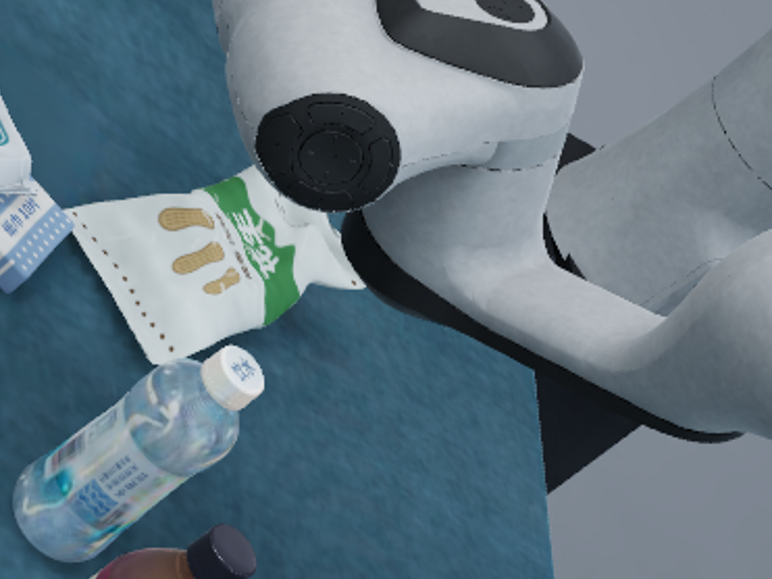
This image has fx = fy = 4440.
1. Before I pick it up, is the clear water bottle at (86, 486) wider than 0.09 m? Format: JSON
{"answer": false}
